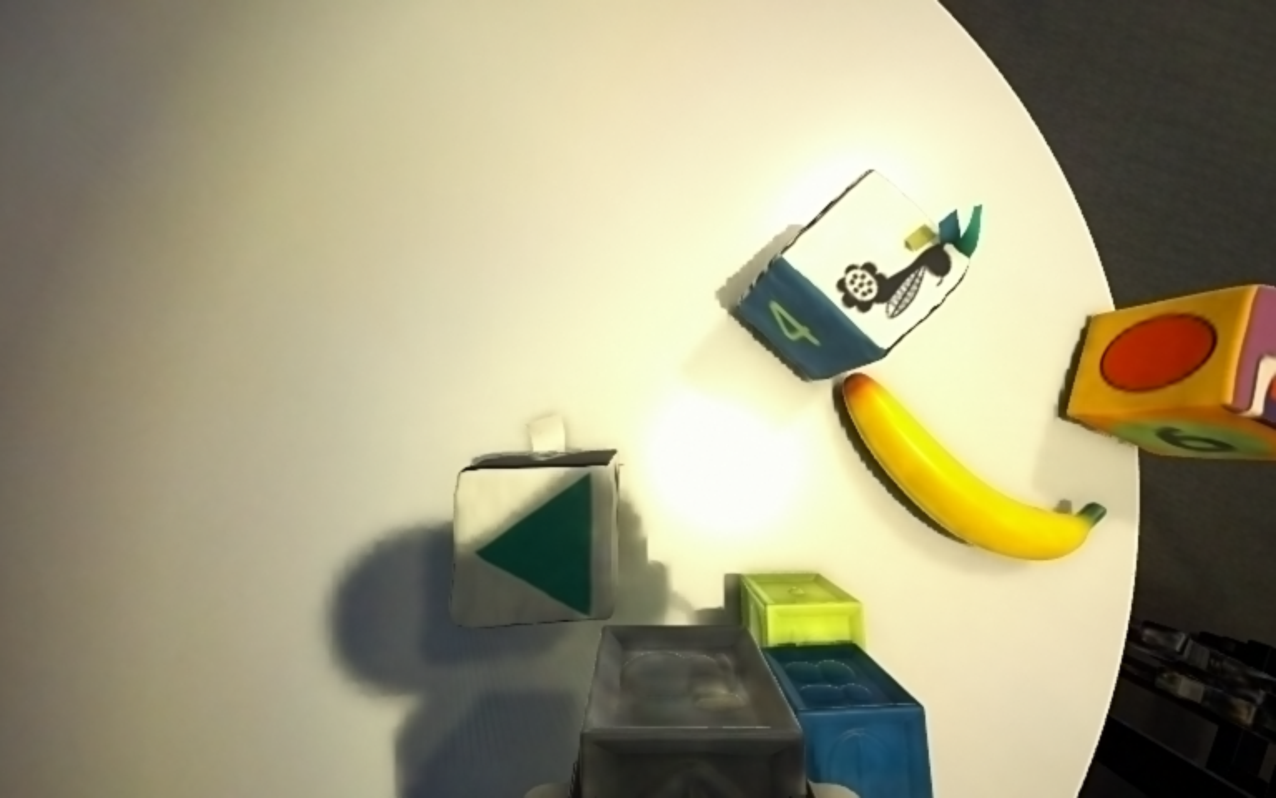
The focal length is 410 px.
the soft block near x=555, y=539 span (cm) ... 12
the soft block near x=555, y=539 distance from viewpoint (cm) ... 20
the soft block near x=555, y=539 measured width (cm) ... 8
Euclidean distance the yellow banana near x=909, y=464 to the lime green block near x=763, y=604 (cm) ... 13
